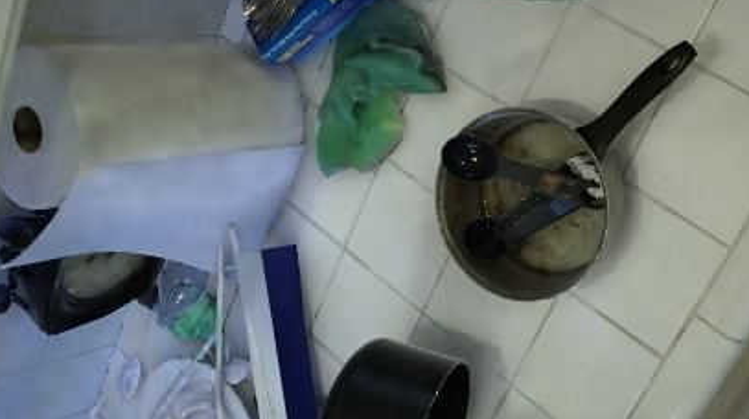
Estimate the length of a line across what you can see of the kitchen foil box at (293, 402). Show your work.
Actual size ≈ 6.1 cm
Opposite edges: (257, 407), (316, 399)
Size in pixels = sqrt((316 - 257)^2 + (407 - 399)^2) = 60 px
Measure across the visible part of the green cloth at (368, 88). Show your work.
Actual size ≈ 16.6 cm
Opposite edges: (316, 150), (423, 25)
Size in pixels = sqrt((423 - 316)^2 + (150 - 25)^2) = 165 px
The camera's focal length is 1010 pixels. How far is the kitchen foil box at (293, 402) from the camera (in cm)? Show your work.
Depth = focal length * actual size / size in pixels = 1010 * 6.1 / 60 = 102.7 cm
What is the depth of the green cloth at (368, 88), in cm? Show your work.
Depth = focal length * actual size / size in pixels = 1010 * 16.6 / 165 = 101.6 cm
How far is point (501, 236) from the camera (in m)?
0.870
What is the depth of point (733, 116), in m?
0.773
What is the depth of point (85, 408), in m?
1.341
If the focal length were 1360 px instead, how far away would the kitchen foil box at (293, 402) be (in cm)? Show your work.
Depth = focal length * actual size / size in pixels = 1360 * 6.1 / 60 = 138.3 cm
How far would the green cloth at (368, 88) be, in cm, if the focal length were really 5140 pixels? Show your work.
Depth = focal length * actual size / size in pixels = 5140 * 16.6 / 165 = 517.1 cm
